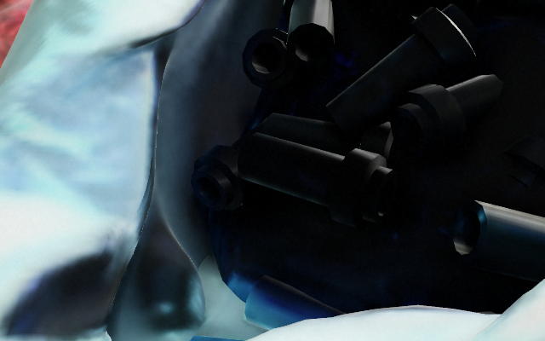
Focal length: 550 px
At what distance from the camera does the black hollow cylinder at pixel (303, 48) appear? 0.215m
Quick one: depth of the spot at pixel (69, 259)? 0.145m
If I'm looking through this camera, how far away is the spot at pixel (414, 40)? 0.181m
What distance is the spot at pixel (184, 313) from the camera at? 0.190m
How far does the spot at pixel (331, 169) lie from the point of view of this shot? 0.174m
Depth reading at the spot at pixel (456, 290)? 0.164m
